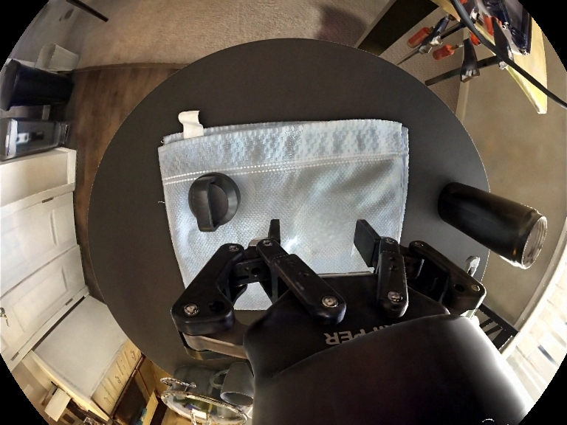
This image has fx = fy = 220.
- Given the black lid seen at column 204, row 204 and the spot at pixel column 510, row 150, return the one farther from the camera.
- Of the black lid seen at column 204, row 204 and the spot at pixel column 510, row 150, the one farther from the camera is the spot at pixel column 510, row 150.
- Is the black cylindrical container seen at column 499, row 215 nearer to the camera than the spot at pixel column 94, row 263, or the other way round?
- Looking at the spot at pixel column 94, row 263 and the black cylindrical container seen at column 499, row 215, the camera sits closer to the black cylindrical container seen at column 499, row 215.
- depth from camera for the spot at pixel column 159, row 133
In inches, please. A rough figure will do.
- Along the camera's viewing axis, the spot at pixel column 159, row 133 is 12 inches out.
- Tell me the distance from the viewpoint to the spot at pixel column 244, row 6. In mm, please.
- From the viewpoint of this photo, the spot at pixel column 244, row 6 is 798 millimetres away.
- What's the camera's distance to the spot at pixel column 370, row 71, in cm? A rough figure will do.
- The spot at pixel column 370, row 71 is at a depth of 28 centimetres.
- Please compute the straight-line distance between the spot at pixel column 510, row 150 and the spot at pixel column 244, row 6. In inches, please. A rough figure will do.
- The real-world distance between the spot at pixel column 510, row 150 and the spot at pixel column 244, row 6 is approximately 59 inches.
